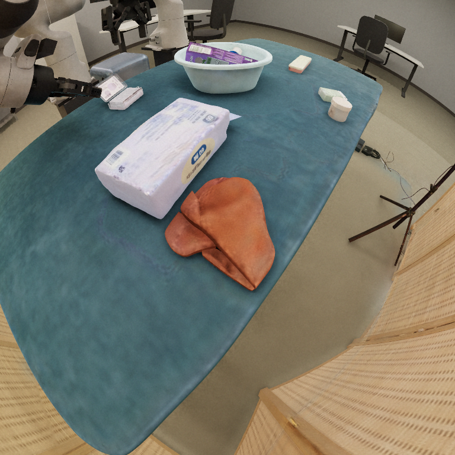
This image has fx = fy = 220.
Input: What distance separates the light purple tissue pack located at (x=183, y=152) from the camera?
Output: 28.0 centimetres
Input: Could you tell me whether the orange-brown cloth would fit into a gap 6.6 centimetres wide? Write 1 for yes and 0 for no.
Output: 0
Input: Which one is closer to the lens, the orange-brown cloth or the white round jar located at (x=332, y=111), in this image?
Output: the orange-brown cloth
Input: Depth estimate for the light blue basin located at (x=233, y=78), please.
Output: 44.7 centimetres
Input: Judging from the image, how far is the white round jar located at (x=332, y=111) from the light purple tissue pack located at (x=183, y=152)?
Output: 39.9 centimetres
